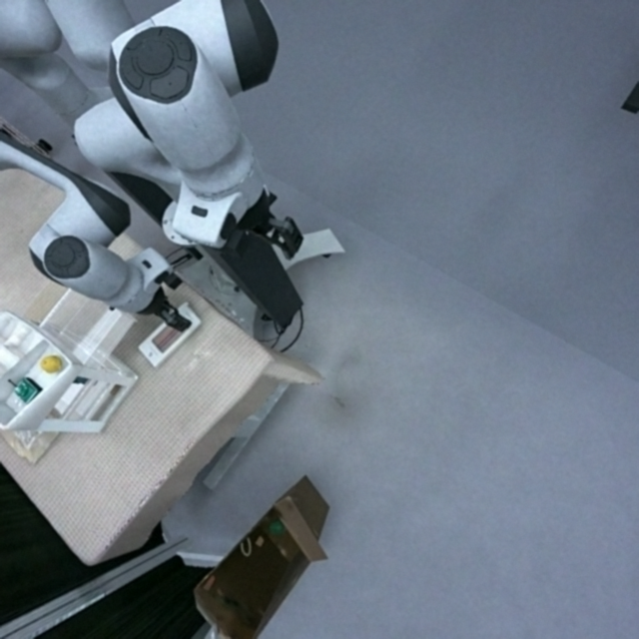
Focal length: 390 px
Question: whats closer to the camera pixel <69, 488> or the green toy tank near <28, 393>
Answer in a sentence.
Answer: Looking at pixel <69, 488> and the green toy tank near <28, 393>, the camera sits closer to the green toy tank near <28, 393>.

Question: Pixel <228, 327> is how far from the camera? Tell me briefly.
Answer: Along the camera's viewing axis, pixel <228, 327> is 93.7 centimetres out.

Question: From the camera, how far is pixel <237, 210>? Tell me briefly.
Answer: Pixel <237, 210> has a depth from the camera of 45.8 centimetres.

